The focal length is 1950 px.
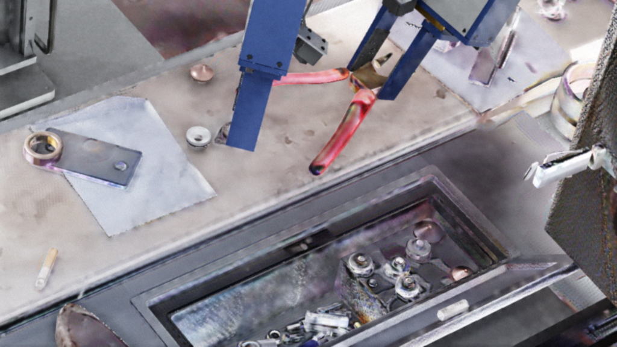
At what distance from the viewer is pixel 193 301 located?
1.87 m

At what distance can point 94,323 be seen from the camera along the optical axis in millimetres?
1790

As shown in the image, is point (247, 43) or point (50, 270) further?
point (50, 270)

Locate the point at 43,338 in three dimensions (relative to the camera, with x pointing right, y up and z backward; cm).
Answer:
(-24.5, -15.3, -180.1)

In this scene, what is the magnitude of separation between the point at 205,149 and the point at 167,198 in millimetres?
81

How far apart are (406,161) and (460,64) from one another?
0.15 metres

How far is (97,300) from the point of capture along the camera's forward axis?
1842 millimetres

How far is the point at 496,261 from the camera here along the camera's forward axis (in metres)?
1.97

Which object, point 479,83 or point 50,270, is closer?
point 50,270

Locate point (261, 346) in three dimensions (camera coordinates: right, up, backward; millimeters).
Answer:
(-47, -170, -1923)

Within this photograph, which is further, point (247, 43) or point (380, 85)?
point (380, 85)

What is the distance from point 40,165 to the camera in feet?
6.28

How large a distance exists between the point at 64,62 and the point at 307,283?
849 millimetres

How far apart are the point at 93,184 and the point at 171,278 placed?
0.13 m

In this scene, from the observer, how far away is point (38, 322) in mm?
1814

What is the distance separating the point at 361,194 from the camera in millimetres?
1990

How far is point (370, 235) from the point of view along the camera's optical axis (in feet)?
6.52
